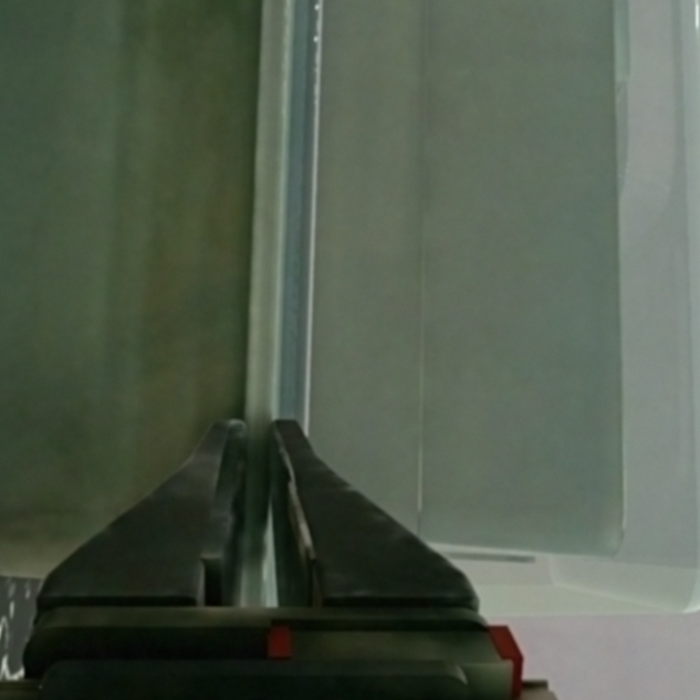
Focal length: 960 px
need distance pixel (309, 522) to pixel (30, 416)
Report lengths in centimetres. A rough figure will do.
10 centimetres
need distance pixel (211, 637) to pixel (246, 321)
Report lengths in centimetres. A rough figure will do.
11 centimetres
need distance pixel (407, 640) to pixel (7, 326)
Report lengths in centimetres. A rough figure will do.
14 centimetres
